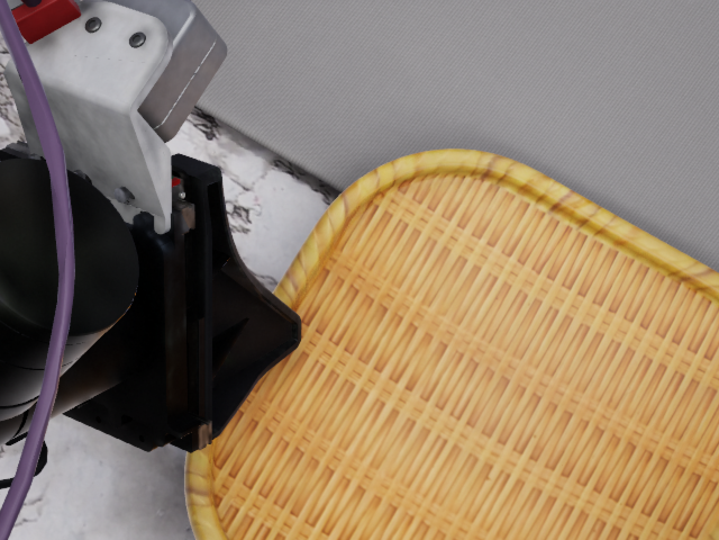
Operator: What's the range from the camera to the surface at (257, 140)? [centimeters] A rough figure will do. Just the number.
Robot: 102
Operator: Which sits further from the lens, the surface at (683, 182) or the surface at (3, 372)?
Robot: surface at (683, 182)
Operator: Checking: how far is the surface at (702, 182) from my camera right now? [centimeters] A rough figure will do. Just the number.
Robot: 103
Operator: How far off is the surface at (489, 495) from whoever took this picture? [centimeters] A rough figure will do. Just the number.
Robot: 96
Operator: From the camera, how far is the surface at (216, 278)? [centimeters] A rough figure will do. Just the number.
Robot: 90
